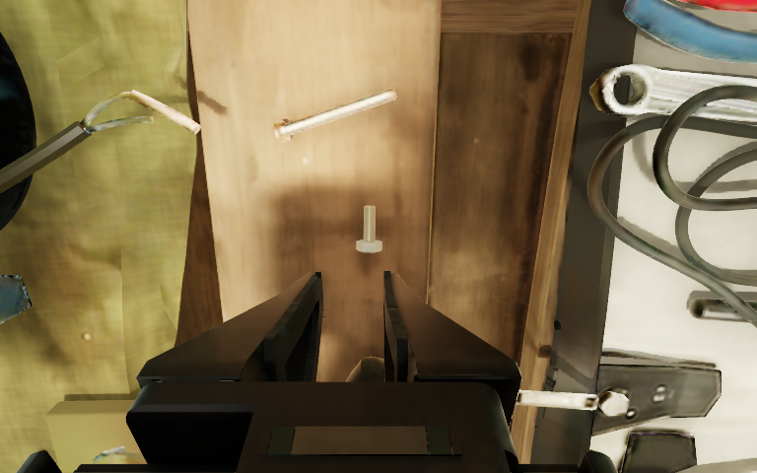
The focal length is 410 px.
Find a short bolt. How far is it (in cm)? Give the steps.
Position in the image: (368, 247)
Edges: (369, 206), (369, 252)
Apparent span = 252 − 206 = 46 px
Real span ≈ 1.9 cm
Depth = focal length × real span / apparent span = 410 × 1.9 / 46 = 16.9 cm
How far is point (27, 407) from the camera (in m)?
0.198
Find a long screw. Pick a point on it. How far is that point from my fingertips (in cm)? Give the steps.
Where the fingertips would meet: pixel (353, 284), depth ≈ 15.9 cm
Long screw: pixel (300, 124), depth ≈ 15.8 cm
Ahead = object depth − fingertip depth = 15.8 − 15.9 = -0.1 cm
Right of the fingertips ≈ -2.1 cm
Down from the fingertips ≈ -6.2 cm
Distance = √(ahead² + right² + down²) = √((-0.1)² + (-2.1)² + (-6.2)²) = 6.5 cm
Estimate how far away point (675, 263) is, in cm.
15.0
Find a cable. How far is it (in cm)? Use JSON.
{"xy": [662, 146], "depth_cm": 13.5}
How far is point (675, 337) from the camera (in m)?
0.178
